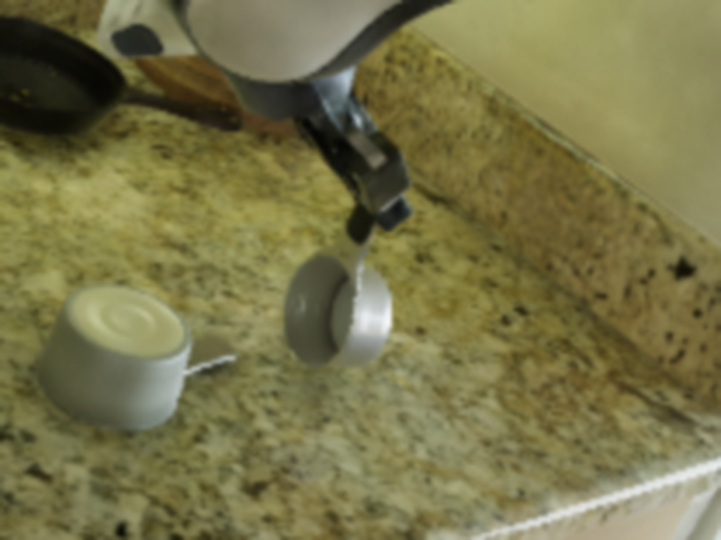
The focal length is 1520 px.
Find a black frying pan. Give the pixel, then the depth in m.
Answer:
[39, 57], 1.227 m

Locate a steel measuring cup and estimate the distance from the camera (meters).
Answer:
(327,282), 0.995 meters

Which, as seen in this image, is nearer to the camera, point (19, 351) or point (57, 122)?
point (19, 351)

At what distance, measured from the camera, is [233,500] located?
846mm

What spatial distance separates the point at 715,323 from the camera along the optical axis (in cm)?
115.7

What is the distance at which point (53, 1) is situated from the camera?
1297mm

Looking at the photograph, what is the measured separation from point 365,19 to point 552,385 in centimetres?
53.4

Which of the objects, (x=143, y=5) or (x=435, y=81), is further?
(x=435, y=81)

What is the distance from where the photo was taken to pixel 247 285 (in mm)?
1056

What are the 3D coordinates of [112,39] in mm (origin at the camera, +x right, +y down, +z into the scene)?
(-133, -124, 806)

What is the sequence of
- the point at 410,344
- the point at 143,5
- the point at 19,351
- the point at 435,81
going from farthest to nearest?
the point at 435,81 → the point at 410,344 → the point at 19,351 → the point at 143,5

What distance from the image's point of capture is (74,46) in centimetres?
122.8

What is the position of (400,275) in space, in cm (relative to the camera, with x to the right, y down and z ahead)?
(3.0, 0.4, 115.9)

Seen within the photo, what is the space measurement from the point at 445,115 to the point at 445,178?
0.054m

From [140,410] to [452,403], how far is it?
0.825 ft

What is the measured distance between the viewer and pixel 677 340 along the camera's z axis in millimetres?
1181

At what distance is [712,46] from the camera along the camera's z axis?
3.804 ft

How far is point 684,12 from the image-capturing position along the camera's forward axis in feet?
3.848

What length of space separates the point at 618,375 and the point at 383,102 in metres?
0.360
